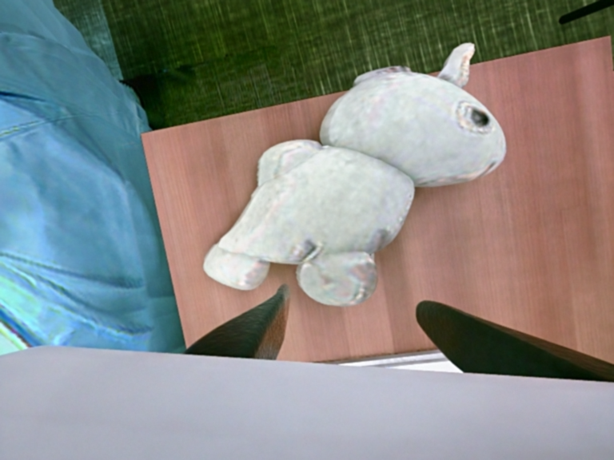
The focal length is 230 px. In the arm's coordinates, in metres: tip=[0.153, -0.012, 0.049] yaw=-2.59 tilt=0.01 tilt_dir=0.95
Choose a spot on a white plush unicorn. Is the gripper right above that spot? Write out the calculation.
White plush unicorn: at (424, 132)
Spot straight below the gripper: (348, 292)
Gap right in the picture ≈ 0.042 m
Gap up in the picture ≈ 0.113 m
Picture right, in the arm's axes = (cos(yaw), sin(yaw)) = (cos(-2.59), sin(-2.59)) = (-0.852, -0.524)
Picture up, in the arm's axes = (-sin(yaw), cos(yaw)) = (0.524, -0.852)
Move = gap right × picture right + gap up × picture up = 0.042 × (-0.852, -0.524) + 0.113 × (0.524, -0.852) = (0.023, -0.118) m
Goal = tip + move = (0.153, -0.012) + (0.023, -0.118) = (0.176, -0.130) m
Distance to move = √(0.023² + (-0.118)²) = 0.120 m
Lined up (within 0.02 m)? 0.120 ≥ 0.02, so no
